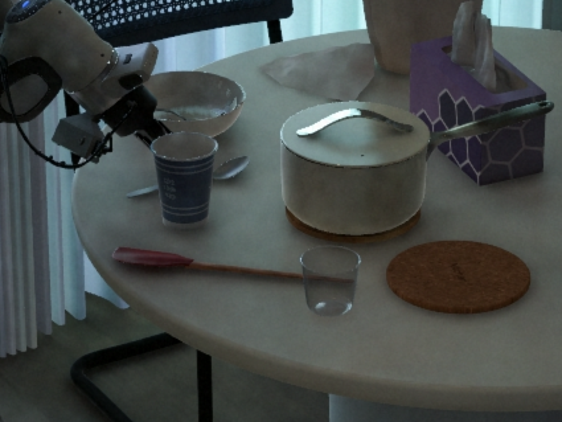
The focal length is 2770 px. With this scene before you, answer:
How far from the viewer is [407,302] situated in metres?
3.587

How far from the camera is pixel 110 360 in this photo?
16.412ft

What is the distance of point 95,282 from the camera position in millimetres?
5209

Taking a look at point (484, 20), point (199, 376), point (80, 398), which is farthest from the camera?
point (80, 398)

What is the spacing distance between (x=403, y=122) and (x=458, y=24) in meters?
0.247

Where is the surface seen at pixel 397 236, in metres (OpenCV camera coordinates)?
(0.158, 0.034, 3.753)

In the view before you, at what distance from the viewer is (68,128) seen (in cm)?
381.6

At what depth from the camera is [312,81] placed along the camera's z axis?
164.91 inches

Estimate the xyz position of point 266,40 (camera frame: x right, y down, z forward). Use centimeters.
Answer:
(-2.7, -31.5, 512.9)

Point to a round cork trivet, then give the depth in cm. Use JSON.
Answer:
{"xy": [501, 273], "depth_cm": 364.1}

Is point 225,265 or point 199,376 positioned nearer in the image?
point 225,265

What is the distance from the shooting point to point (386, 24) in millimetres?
4189

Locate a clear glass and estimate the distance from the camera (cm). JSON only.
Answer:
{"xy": [337, 286], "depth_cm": 352.3}

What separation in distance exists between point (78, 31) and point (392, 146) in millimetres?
449

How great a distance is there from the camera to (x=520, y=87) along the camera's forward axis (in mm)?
3951

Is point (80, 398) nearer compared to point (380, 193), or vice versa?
point (380, 193)

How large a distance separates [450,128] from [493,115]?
0.486ft

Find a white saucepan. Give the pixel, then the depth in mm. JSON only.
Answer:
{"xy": [397, 189], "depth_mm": 3699}

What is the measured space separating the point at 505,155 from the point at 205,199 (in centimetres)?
44.3

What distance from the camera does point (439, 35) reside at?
4.185 meters
